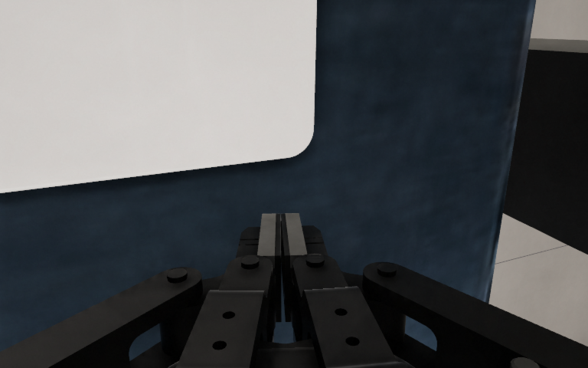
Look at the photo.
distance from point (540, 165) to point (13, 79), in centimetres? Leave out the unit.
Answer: 35.0
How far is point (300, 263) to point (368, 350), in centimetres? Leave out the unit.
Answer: 4.3
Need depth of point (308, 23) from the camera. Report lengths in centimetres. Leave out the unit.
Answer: 15.2
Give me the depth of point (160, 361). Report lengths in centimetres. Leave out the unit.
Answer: 10.6
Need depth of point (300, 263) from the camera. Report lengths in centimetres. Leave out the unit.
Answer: 11.4
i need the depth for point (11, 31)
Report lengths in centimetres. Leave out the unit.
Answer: 12.0
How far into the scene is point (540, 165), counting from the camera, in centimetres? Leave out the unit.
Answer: 33.6
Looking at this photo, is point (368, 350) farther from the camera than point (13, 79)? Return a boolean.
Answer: False
